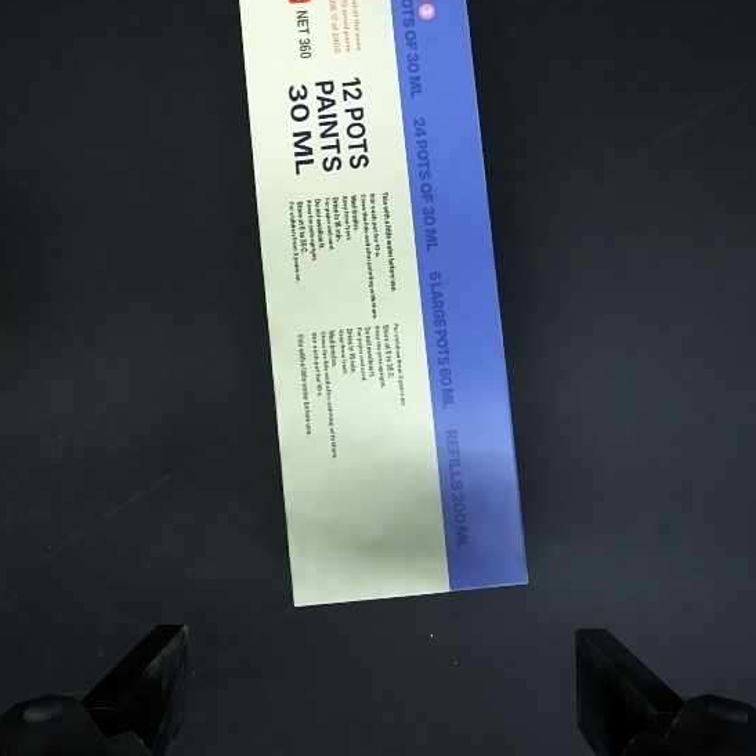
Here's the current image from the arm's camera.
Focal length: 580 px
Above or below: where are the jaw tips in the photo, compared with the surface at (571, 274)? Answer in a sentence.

In the photo, the jaw tips are below the surface at (571, 274).

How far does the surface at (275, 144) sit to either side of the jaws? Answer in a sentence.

To be in line with the surface at (275, 144), the fingertips should slide 32mm left.

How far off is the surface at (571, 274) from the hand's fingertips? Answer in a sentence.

The surface at (571, 274) sits 150mm from the gripper's fingertips.

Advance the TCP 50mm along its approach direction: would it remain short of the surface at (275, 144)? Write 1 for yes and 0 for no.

0

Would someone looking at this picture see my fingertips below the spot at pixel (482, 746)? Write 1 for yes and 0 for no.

0.

